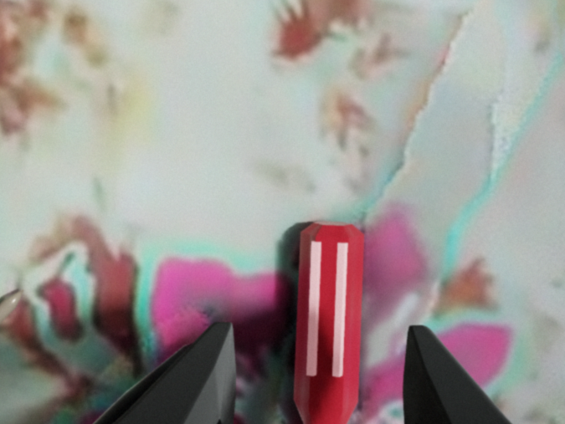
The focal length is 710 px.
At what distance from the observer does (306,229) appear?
141 millimetres

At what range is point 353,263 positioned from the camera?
13.8 cm

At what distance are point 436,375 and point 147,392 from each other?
0.04 m

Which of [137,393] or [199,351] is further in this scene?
[137,393]

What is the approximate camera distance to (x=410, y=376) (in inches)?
4.19

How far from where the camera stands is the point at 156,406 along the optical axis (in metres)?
0.08

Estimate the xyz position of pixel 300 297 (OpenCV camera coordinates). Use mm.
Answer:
(4, 17, 142)

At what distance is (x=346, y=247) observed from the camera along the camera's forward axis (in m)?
0.14

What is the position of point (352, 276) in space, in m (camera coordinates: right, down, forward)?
(0.014, 0.013, 0.138)

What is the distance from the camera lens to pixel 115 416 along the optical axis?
0.14 metres

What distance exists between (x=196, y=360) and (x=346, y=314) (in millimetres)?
48

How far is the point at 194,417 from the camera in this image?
85 millimetres

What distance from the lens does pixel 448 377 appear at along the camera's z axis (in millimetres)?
90

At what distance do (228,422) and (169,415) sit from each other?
31 millimetres

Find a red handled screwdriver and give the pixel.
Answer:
(323, 326)
